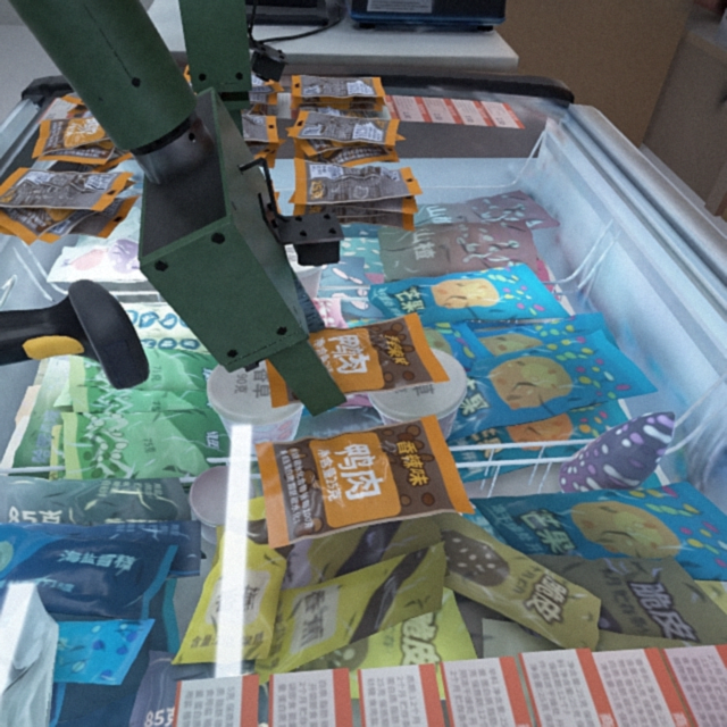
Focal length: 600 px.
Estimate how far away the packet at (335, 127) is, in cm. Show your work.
Physical size ~ 11.3 cm
Edge pixels: (295, 123), (396, 133)
Size in the image = sqrt((396 - 295)**2 + (133 - 123)**2) = 101 px
Depth = focal length * physical size / size in the image = 600 * 11.3 / 101 = 67.1 cm
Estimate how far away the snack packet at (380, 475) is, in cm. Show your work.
Physical size ~ 11.4 cm
Edge pixels: (263, 496), (455, 463)
Size in the image = sqrt((455 - 263)**2 + (496 - 463)**2) = 195 px
Depth = focal length * physical size / size in the image = 600 * 11.4 / 195 = 35.1 cm
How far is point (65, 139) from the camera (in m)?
0.620
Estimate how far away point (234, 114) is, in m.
0.463
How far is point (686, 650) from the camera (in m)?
0.290
